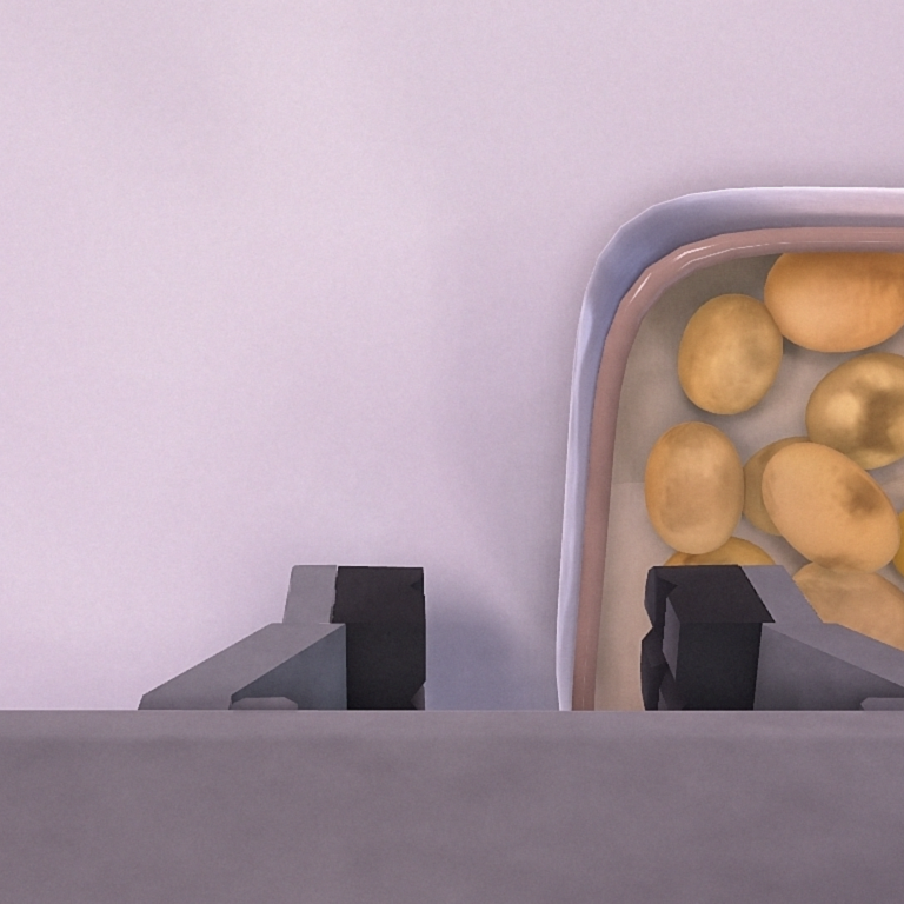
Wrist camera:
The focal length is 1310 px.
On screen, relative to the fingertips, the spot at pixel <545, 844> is lower.
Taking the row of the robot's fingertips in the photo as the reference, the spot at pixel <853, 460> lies above it.
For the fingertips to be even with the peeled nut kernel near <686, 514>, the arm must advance 34 mm.
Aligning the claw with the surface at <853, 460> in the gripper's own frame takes 48 mm right and 7 mm up.
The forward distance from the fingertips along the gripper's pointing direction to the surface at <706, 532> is 34 mm.
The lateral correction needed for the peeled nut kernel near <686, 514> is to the right.
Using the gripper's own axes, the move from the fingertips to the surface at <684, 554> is 27 mm right, 10 mm down and 41 mm forward.
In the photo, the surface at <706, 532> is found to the right of the gripper.
